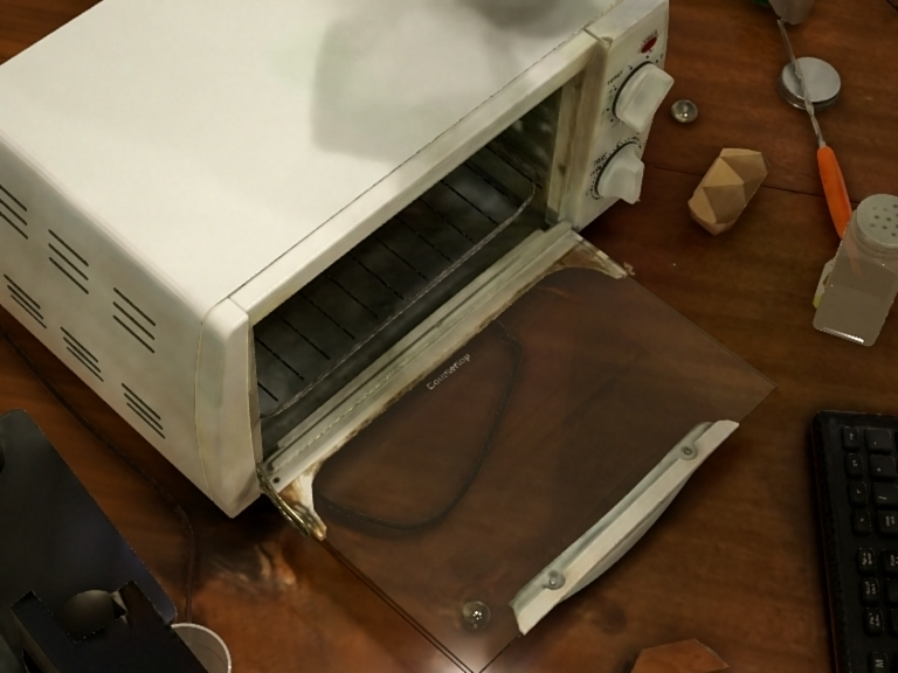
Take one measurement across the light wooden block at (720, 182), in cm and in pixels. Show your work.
True size ≈ 3.4 cm
Endpoints: (706, 173), (748, 201)
Apparent size = √((748 - 706)² + (201 - 173)²) = 50 px
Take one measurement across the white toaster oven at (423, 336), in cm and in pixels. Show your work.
True size ≈ 41.4 cm
Endpoints: (36, 336), (712, 336)
Apparent size = 712 - 36 = 676 px
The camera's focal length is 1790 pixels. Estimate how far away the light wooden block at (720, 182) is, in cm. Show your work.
Depth = focal length · true size / apparent size = 1790 · 3.4 / 50 = 121.7 cm
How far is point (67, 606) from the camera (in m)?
0.731
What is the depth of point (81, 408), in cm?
110.7
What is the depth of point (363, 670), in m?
1.022
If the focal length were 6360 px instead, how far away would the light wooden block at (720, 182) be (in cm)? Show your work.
Depth = focal length · true size / apparent size = 6360 · 3.4 / 50 = 432.5 cm
